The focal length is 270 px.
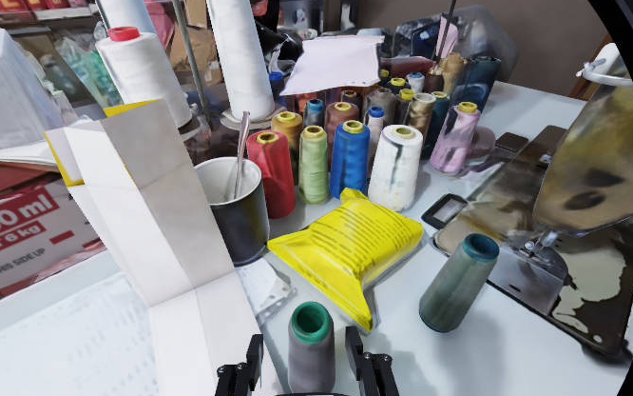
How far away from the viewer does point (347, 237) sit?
0.274m

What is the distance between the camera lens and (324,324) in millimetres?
151

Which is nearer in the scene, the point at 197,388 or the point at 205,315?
the point at 197,388

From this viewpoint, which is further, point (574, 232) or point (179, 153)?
point (574, 232)

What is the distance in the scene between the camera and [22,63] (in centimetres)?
46.3

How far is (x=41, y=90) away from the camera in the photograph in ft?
1.582

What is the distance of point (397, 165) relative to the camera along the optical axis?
1.069 ft

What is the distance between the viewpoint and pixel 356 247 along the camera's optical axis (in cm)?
26.4

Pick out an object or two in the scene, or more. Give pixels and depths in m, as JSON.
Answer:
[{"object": "grey-green thread cone", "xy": [457, 276], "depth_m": 0.207}, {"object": "yellow packet", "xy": [337, 255], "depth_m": 0.259}, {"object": "sewing machine", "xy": [616, 180], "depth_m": 0.217}, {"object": "lilac sheet", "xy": [331, 68], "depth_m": 0.430}, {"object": "dark grey thread cone", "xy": [315, 344], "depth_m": 0.148}, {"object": "white thread cone", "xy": [144, 60], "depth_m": 0.296}]

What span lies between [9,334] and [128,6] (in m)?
0.417

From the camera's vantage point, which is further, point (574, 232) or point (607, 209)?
point (574, 232)

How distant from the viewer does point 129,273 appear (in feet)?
0.777

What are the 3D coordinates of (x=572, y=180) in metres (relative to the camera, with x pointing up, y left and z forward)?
(0.015, -0.220, 0.237)

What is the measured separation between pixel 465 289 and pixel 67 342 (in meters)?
0.348

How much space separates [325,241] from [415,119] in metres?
0.231

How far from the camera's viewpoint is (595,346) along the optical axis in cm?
24.6

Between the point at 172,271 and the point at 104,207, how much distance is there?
0.080 metres

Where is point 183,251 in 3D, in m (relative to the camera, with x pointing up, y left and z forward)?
(-0.047, 0.117, 0.235)
